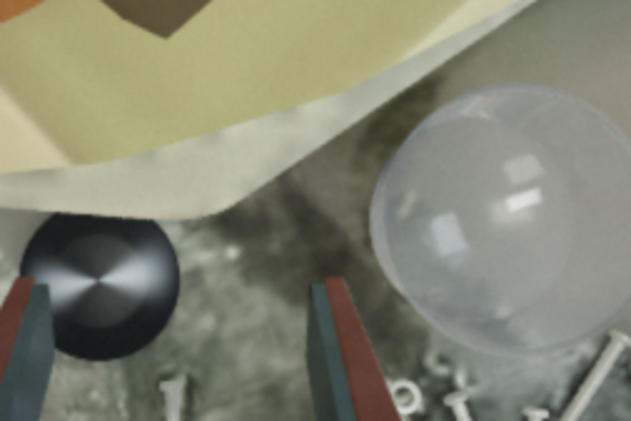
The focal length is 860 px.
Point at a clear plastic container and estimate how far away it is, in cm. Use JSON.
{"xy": [505, 208], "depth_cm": 25.3}
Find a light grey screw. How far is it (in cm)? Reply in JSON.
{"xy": [462, 417], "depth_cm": 24.6}
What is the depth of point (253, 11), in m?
0.256
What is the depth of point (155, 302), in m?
0.248
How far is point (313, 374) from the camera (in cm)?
17.7
